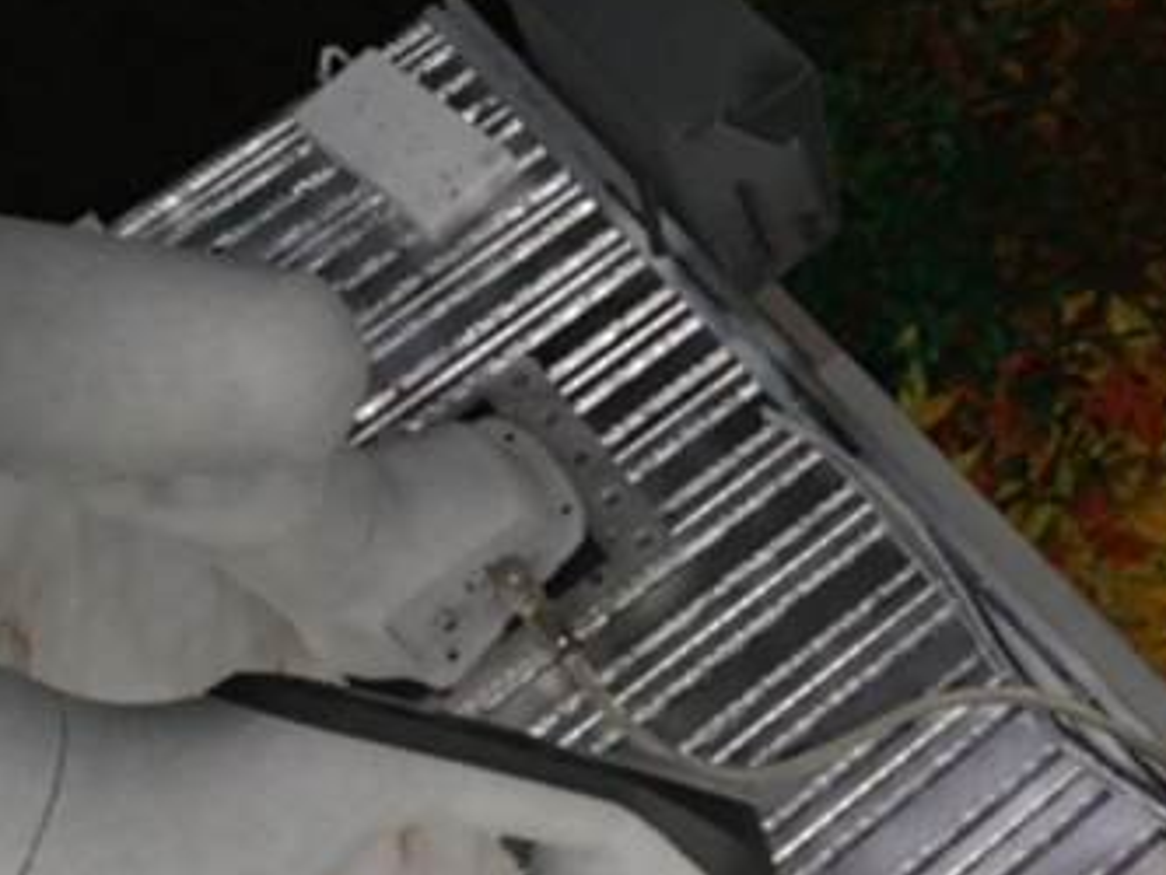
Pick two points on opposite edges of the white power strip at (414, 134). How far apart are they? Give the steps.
Real size ≈ 10.2 cm
Edges: (370, 188), (442, 101)
Size in the image = √((442 − 370)² + (188 − 101)²) = 113 px
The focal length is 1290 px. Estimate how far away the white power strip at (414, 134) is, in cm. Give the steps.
Distance from the camera = focal length × real size ÷ size in the image = 1290 × 10.2 ÷ 113 = 116.4 cm
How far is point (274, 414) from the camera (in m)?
0.60
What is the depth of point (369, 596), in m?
0.84
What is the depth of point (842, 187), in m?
1.20
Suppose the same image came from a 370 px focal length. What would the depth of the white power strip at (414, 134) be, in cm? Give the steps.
Distance from the camera = focal length × real size ÷ size in the image = 370 × 10.2 ÷ 113 = 33.4 cm
